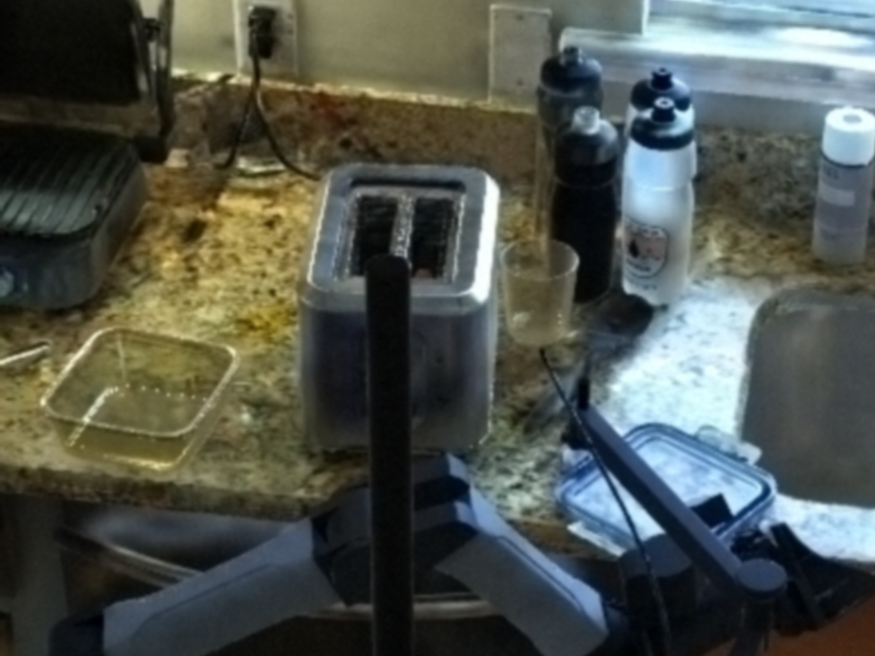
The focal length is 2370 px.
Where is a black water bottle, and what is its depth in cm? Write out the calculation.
Location: (575, 225)
Edge pixels: (549, 226), (617, 226)
Apparent size = 617 − 549 = 68 px
Real size ≈ 7.3 cm
Depth = focal length × real size / apparent size = 2370 × 7.3 / 68 = 254.4 cm
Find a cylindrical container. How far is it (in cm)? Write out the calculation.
Location: (830, 240)
Edge pixels: (836, 264), (853, 108)
Apparent size = √((853 − 836)² + (264 − 108)²) = 157 px
Real size ≈ 18.3 cm
Depth = focal length × real size / apparent size = 2370 × 18.3 / 157 = 276.2 cm
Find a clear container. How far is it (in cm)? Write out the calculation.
Location: (125, 421)
Edge pixels: (52, 383), (223, 415)
Apparent size = √((223 − 52)² + (415 − 383)²) = 174 px
Real size ≈ 16.8 cm
Depth = focal length × real size / apparent size = 2370 × 16.8 / 174 = 228.8 cm
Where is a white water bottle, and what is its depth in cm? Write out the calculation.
Location: (650, 197)
Edge pixels: (624, 220), (691, 223)
Apparent size = √((691 − 624)² + (223 − 220)²) = 67 px
Real size ≈ 7.3 cm
Depth = focal length × real size / apparent size = 2370 × 7.3 / 67 = 258.2 cm
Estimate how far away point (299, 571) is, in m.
1.95
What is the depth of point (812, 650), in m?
2.37
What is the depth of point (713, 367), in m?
2.53
